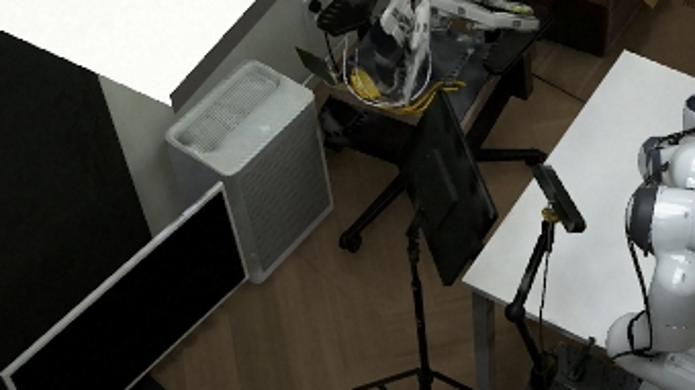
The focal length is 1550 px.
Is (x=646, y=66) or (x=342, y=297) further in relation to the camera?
(x=342, y=297)

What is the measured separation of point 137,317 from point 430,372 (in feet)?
2.548

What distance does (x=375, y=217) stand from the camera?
440.0 centimetres

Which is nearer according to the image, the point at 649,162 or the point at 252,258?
the point at 649,162

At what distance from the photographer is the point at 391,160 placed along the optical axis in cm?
411.5

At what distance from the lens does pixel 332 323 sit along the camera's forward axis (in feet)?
14.155

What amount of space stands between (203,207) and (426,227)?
2.923ft

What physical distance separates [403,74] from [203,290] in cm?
78.1

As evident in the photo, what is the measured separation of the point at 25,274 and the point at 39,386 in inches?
12.87

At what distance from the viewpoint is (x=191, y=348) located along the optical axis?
4316mm

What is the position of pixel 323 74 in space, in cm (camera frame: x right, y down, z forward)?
(-6.3, -32.5, 418.1)

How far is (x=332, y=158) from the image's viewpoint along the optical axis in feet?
15.334

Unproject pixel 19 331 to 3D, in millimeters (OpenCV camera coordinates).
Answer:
(-837, 350, 4050)

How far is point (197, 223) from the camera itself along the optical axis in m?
3.939

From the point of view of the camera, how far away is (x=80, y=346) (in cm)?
382.5

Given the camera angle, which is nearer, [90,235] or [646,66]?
[646,66]

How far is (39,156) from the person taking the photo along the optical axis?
12.503 feet
